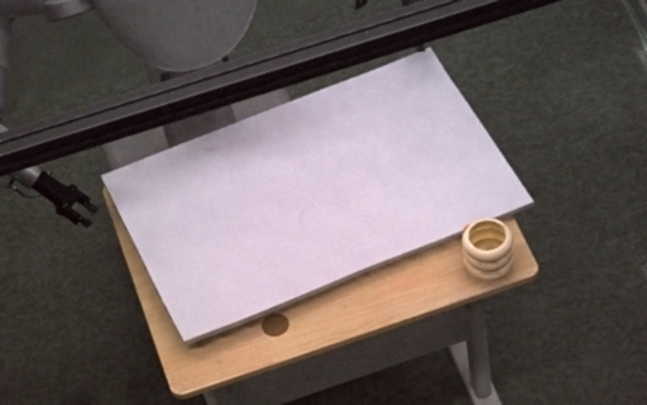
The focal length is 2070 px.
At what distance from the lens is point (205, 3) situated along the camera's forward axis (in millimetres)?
4226

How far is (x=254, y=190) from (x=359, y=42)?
5.681 feet

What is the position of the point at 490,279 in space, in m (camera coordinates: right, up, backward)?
(0.343, -0.157, -4.245)

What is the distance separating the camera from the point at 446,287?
13.998 feet

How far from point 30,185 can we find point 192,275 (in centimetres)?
40.3

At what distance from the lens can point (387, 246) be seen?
14.141ft

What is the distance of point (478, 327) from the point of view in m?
4.56

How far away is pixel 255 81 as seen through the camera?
271.3cm

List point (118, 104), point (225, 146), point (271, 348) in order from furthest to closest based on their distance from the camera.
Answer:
point (225, 146) → point (271, 348) → point (118, 104)

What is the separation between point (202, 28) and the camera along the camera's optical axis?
4.26 metres

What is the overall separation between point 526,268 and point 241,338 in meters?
0.60

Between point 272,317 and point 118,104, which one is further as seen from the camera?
point 272,317

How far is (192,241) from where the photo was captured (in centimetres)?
435.7

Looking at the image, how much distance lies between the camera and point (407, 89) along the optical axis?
4577mm

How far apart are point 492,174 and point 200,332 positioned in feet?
2.36

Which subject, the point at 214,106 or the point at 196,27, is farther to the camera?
the point at 196,27

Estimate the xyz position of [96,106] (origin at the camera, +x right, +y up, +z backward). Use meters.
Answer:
(-0.296, 0.124, -2.703)
